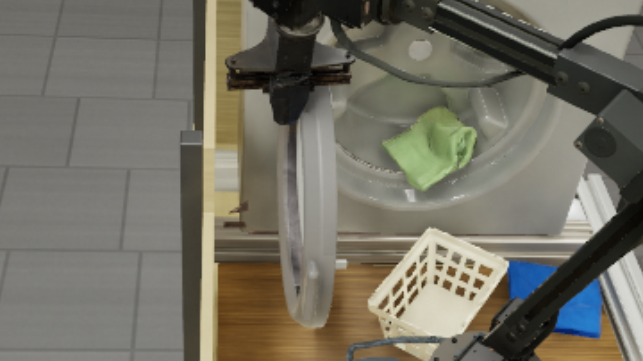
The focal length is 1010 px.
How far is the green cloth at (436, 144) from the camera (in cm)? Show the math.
Physical size ~ 8.3 cm
Endpoints: (402, 168), (465, 125)
Apparent size = sqrt((465 - 402)**2 + (168 - 125)**2) = 76 px
Distance = focal length * physical size / apparent size = 1010 * 8.3 / 76 = 110.3 cm
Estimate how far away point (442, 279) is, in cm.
113.6
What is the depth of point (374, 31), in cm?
109.6
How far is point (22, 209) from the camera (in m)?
2.453
